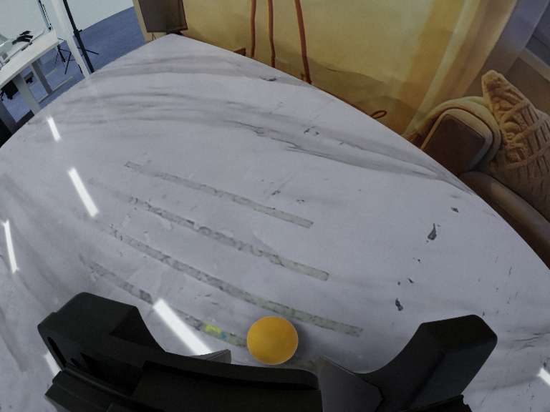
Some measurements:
Input: Which has the larger distance to the camera, the ping pong ball at [273, 331] or point [241, 227]?
Output: point [241, 227]
Input: Next, the distance between the ping pong ball at [273, 331] and point [104, 332].
Output: ~14 centimetres
Input: Looking at this photo, what's the depth of point [104, 332]?
Output: ~4 centimetres
Input: Quick sanity check: point [190, 277] more than 10 centimetres out from the camera?
Output: yes
